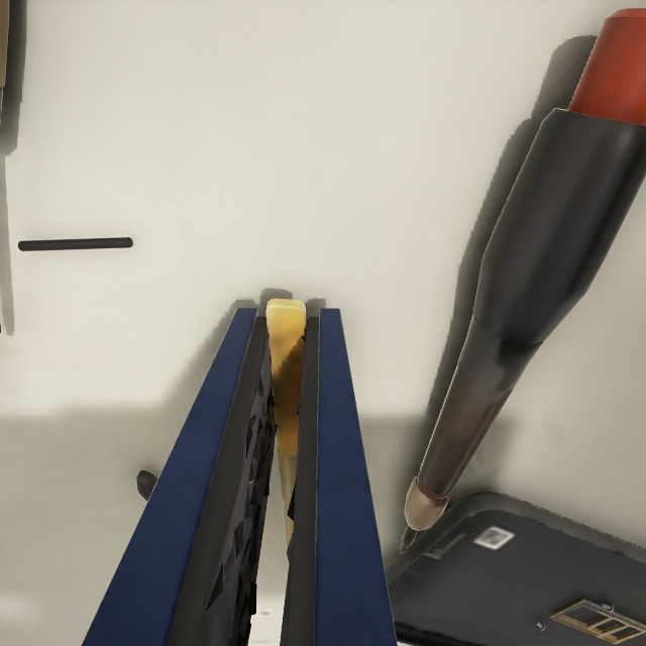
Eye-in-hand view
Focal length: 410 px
Is the small black pin located at (x=37, y=246) more remote from the camera than the surface at (x=65, y=395)?
(A) No
(B) Yes
A
Tell me if the red capped screwdriver located at (x=565, y=198) is farther away than the surface at (x=88, y=256).
(A) Yes
(B) No
B
How far is the red capped screwdriver located at (x=565, y=198) from the small black pin located at (x=37, y=246)?
(A) 9.0 centimetres
(B) 5.4 centimetres
(C) 15.0 centimetres
A
Can you measure the surface at (x=548, y=273) to the surface at (x=259, y=93)?
(A) 5.4 centimetres
(B) 21.1 centimetres
(C) 2.7 centimetres
(D) 10.7 centimetres
A
What's the depth to the surface at (x=548, y=273)?
(A) 10.3 centimetres
(B) 6.4 centimetres
B
How far away from the viewer does the surface at (x=35, y=150) sit?
(A) 13.2 centimetres
(B) 7.0 centimetres
B
please estimate depth for the surface at (x=259, y=93)
(A) 13.4 centimetres
(B) 27.1 centimetres
(C) 6.6 centimetres
(D) 3.2 centimetres
C
In the actual world, the surface at (x=88, y=256) is how far from the surface at (x=35, y=150)?
2.0 centimetres.
